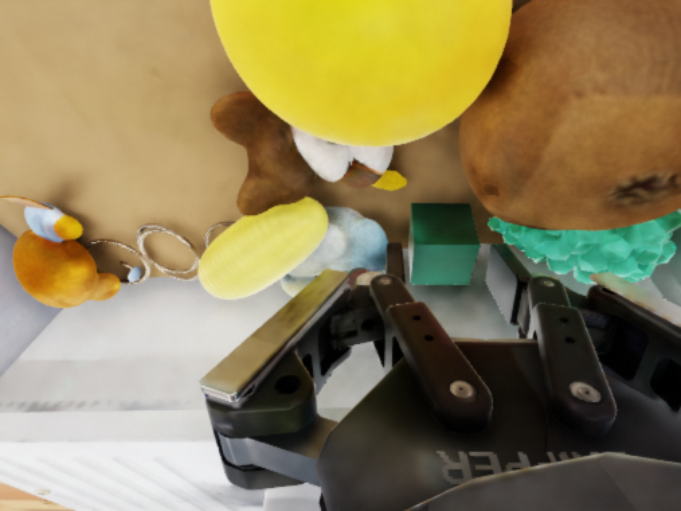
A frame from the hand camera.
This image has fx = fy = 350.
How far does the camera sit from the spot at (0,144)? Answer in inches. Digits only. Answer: 6.4
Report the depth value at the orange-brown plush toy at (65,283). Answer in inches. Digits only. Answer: 7.3
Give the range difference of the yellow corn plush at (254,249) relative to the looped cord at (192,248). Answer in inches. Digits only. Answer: -1.4
